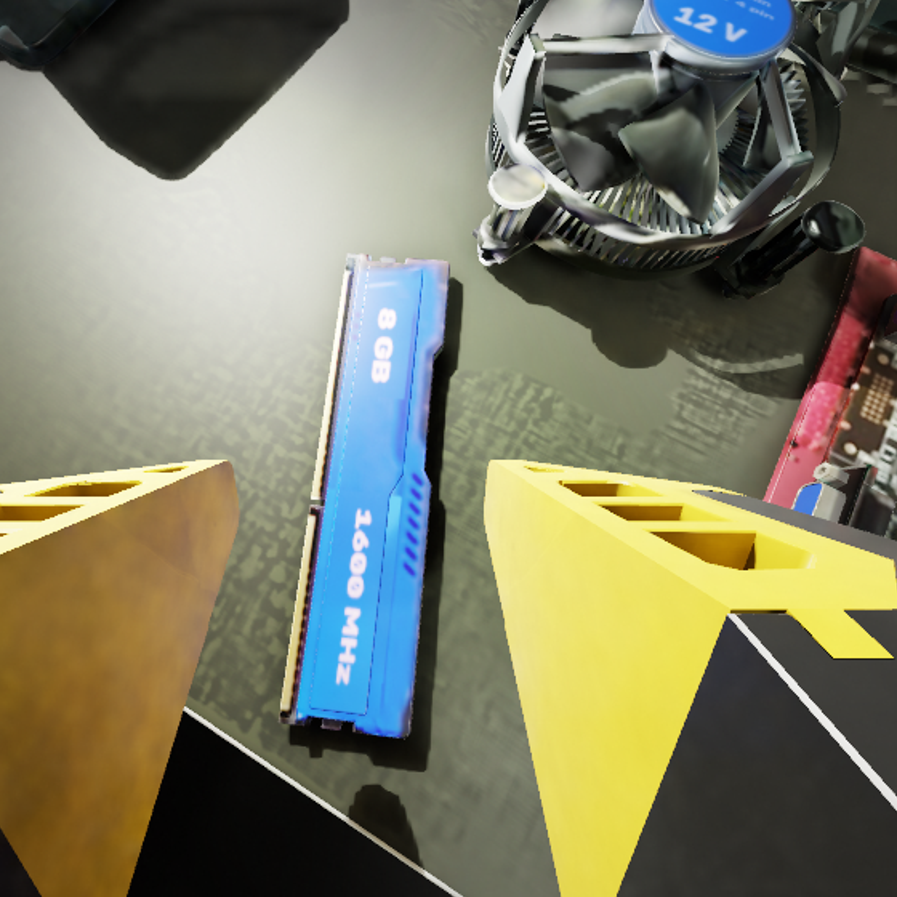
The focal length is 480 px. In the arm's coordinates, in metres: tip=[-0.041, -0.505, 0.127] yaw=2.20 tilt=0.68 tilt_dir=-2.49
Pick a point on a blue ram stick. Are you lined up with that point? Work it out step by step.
Blue ram stick: pixel (357, 553)
Spot straight below the gripper: (371, 500)
Gap right in the image ≈ -0.004 m
Gap up in the image ≈ -0.013 m
Image right, in the arm's axes = (cos(yaw), sin(yaw)) = (cos(2.20), sin(2.20)) = (-0.589, 0.808)
Image up, in the arm's axes = (-sin(yaw), cos(yaw)) = (-0.808, -0.589)
Move = gap right × image right + gap up × image up = -0.004 × (-0.589, 0.808) + (-0.013) × (-0.808, -0.589) = (0.013, 0.004) m
New position = tip + move = (-0.041, -0.505) + (0.013, 0.004) = (-0.028, -0.501) m
Length of the move = √(0.013² + 0.004²) = 0.014 m
Lined up (within 0.02 m)? 0.014 < 0.02, so yes
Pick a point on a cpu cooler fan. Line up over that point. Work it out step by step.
Cpu cooler fan: pixel (707, 165)
Spot straight below the gripper: (371, 500)
Gap right in the image ≈ 0.083 m
Gap up in the image ≈ 0.079 m
Image right, in the arm's axes = (cos(yaw), sin(yaw)) = (cos(2.20), sin(2.20)) = (-0.589, 0.808)
Image up, in the arm's axes = (-sin(yaw), cos(yaw)) = (-0.808, -0.589)
Move = gap right × image right + gap up × image up = 0.083 × (-0.589, 0.808) + 0.079 × (-0.808, -0.589) = (-0.113, 0.021) m
New position = tip + move = (-0.041, -0.505) + (-0.113, 0.021) = (-0.154, -0.484) m
Length of the move = √((-0.113)² + 0.021²) = 0.115 m
Lined up before the move (within 0.02 m)? 0.115 ≥ 0.02, so no
